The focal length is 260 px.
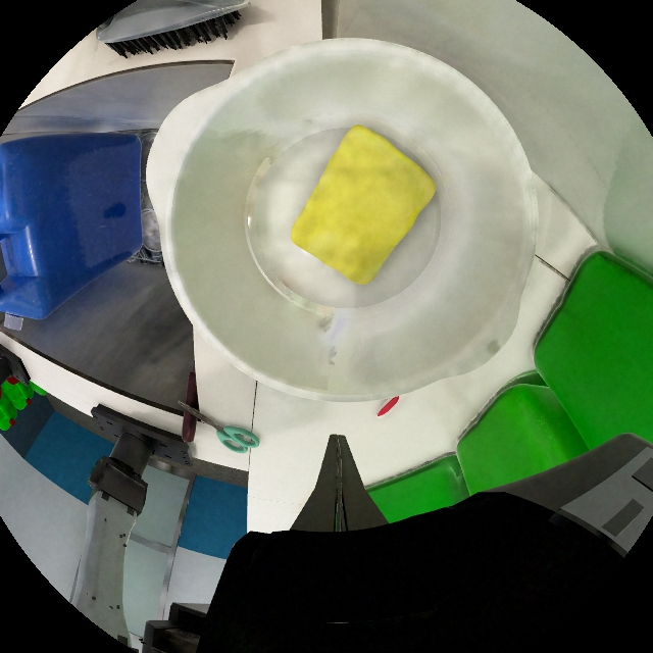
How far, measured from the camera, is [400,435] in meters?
0.33

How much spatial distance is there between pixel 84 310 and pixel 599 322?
811 millimetres

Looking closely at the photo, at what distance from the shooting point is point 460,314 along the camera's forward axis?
0.537 ft

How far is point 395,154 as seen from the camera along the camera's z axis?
0.449ft

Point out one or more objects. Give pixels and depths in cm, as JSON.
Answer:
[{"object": "white plastic basin", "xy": [223, 181], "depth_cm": 13.0}, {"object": "green handled scissors", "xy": [220, 434], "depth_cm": 31.6}, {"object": "blue water jug", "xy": [89, 218], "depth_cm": 31.9}, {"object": "yellow sponge", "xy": [356, 187], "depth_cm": 15.0}]

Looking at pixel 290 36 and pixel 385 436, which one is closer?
pixel 290 36

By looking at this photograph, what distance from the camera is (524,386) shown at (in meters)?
0.26

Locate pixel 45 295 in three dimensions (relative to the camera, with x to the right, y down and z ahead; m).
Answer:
(-0.474, -0.052, 0.250)

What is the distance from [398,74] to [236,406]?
1.111ft

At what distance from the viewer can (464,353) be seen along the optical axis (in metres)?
0.15

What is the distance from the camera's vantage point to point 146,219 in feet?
1.68

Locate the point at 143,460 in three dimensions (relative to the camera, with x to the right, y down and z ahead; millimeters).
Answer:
(-284, 208, 296)

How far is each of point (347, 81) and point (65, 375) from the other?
550 mm

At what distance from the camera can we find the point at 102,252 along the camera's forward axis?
384mm

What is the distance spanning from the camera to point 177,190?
0.10 meters

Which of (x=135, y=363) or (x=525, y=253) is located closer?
(x=525, y=253)

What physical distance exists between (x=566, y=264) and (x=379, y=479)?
1.438 ft
